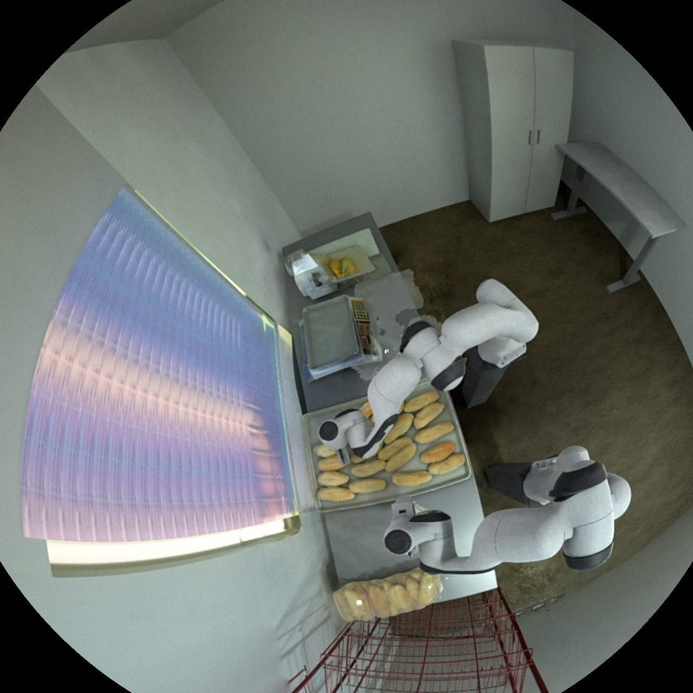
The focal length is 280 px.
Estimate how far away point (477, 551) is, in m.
0.41
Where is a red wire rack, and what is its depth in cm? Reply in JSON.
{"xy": [506, 605], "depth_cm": 72.2}
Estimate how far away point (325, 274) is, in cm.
147.8
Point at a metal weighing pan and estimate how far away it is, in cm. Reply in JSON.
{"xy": [328, 334], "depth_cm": 129.9}
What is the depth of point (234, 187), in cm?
147.1
